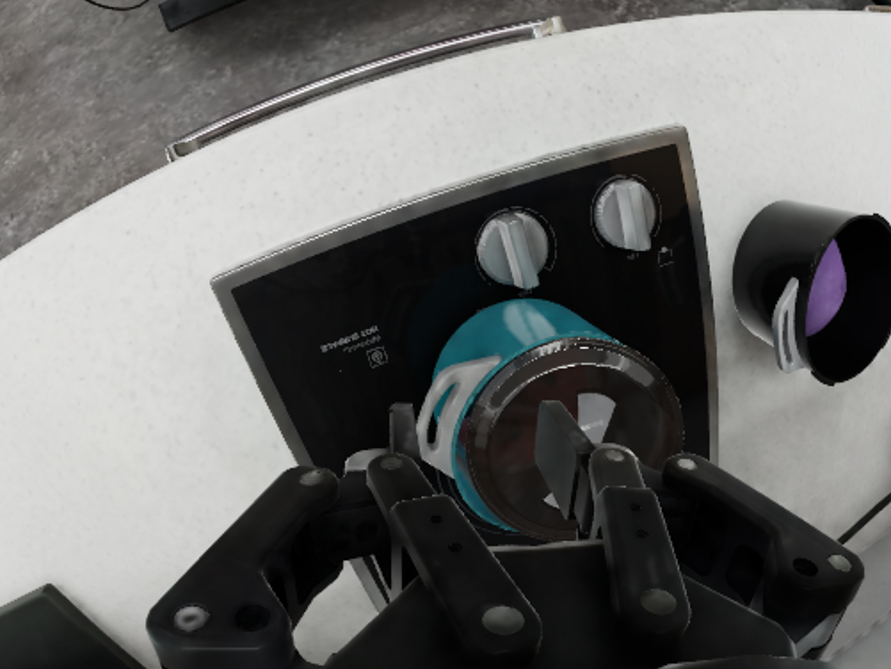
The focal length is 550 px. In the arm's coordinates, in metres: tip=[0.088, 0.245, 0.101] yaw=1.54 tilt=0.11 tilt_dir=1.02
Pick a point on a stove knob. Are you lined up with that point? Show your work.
Stove knob: pixel (521, 253)
Where the gripper would land: (409, 303)
Offset right in the picture ≈ 0.057 m
Offset up in the picture ≈ 0.032 m
Picture right, in the arm's axes = (cos(yaw), sin(yaw)) = (cos(1.54), sin(1.54)) = (0.031, 1.000)
Picture up, in the arm's axes = (-sin(yaw), cos(yaw)) = (-1.000, 0.031)
Move = offset right · picture right + offset up · picture up = 0.057 · (0.031, 1.000) + 0.032 · (-1.000, 0.031) = (-0.030, 0.058) m
Goal = tip + move = (0.088, 0.245) + (-0.030, 0.058) = (0.058, 0.303) m
Length of the move = √((-0.030)² + 0.058²) = 0.065 m
Lined up (within 0.02 m)? 0.065 ≥ 0.02, so no
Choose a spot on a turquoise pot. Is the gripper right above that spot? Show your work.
Turquoise pot: pixel (498, 333)
Where the gripper would land: (409, 303)
Offset right in the picture ≈ 0.036 m
Offset up in the picture ≈ -0.002 m
Picture right, in the arm's axes = (cos(yaw), sin(yaw)) = (cos(1.54), sin(1.54)) = (0.031, 1.000)
Picture up, in the arm's axes = (-sin(yaw), cos(yaw)) = (-1.000, 0.031)
Move = offset right · picture right + offset up · picture up = 0.036 · (0.031, 1.000) + (-0.002) · (-1.000, 0.031) = (0.003, 0.036) m
Goal = tip + move = (0.088, 0.245) + (0.003, 0.036) = (0.091, 0.281) m
Length of the move = √(0.003² + 0.036²) = 0.036 m
Lined up (within 0.02 m)? 0.036 ≥ 0.02, so no
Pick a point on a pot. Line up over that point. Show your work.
Pot: pixel (767, 278)
Where the gripper would land: (409, 303)
Offset right in the picture ≈ 0.223 m
Offset up in the picture ≈ 0.028 m
Picture right, in the arm's axes = (cos(yaw), sin(yaw)) = (cos(1.54), sin(1.54)) = (0.031, 1.000)
Picture up, in the arm's axes = (-sin(yaw), cos(yaw)) = (-1.000, 0.031)
Move = offset right · picture right + offset up · picture up = 0.223 · (0.031, 1.000) + 0.028 · (-1.000, 0.031) = (-0.021, 0.224) m
Goal = tip + move = (0.088, 0.245) + (-0.021, 0.224) = (0.067, 0.469) m
Length of the move = √((-0.021)² + 0.224²) = 0.225 m
Lined up before the move (within 0.02 m)? 0.225 ≥ 0.02, so no
